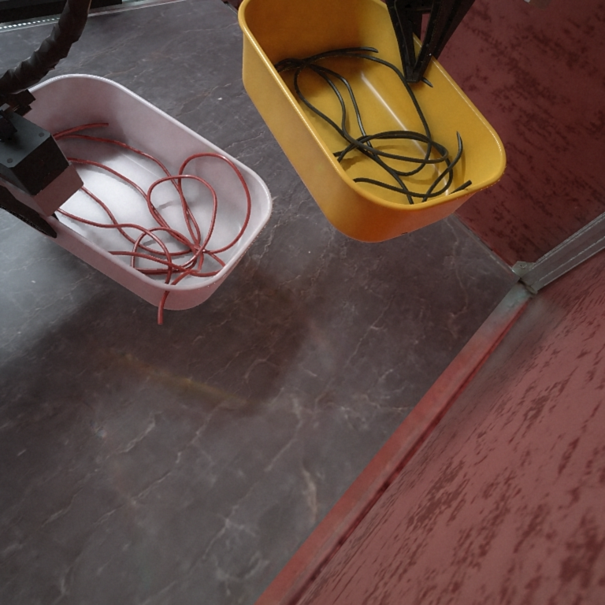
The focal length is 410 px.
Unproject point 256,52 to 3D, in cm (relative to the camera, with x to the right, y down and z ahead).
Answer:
(-3.5, -19.2, 31.4)

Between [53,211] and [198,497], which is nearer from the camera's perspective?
[53,211]

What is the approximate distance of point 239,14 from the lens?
32.6cm

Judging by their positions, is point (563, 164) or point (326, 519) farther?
point (563, 164)

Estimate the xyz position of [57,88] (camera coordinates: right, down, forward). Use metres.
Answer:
(-0.231, -0.202, 0.387)

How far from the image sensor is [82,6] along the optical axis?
0.18 meters

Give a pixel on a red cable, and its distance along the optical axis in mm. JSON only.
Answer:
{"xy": [200, 250], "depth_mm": 401}

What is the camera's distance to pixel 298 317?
0.46 meters

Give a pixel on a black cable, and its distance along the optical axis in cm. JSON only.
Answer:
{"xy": [316, 68], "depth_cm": 41.3}

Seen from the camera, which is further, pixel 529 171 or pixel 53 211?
pixel 529 171

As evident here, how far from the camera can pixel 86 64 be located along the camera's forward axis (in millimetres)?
552

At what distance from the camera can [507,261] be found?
63.1 centimetres

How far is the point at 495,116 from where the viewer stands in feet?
1.83

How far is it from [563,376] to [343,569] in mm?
227

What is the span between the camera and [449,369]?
50.7 cm

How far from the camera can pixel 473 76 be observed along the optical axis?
1.804 feet

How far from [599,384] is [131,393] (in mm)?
362

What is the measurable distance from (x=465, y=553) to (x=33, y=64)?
1.062 feet

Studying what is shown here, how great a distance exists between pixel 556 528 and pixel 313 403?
0.26m
